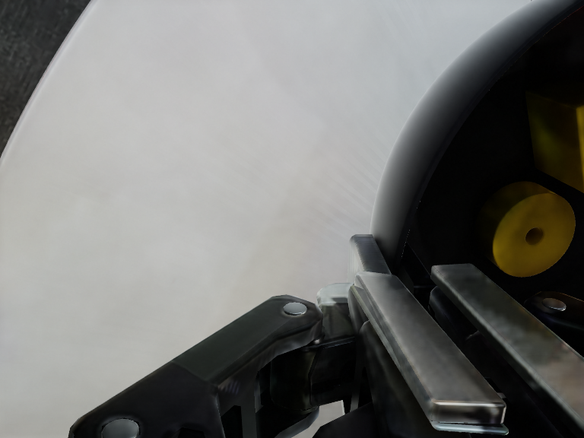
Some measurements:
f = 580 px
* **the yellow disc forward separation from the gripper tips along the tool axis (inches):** 1.4
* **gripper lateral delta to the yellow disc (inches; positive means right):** 2.2
